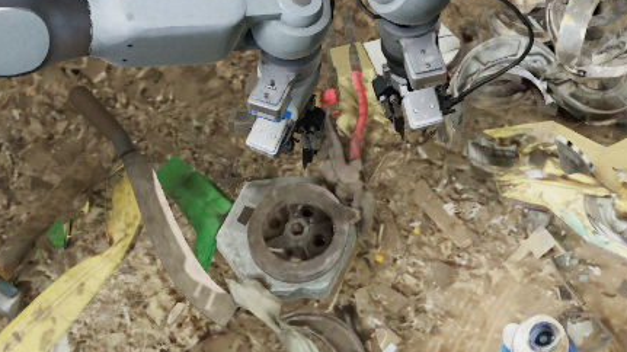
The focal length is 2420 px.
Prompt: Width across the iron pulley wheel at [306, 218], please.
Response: Approximately 0.13 metres

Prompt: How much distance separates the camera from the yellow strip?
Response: Approximately 3.07 metres

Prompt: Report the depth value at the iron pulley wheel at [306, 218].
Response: Approximately 3.10 metres

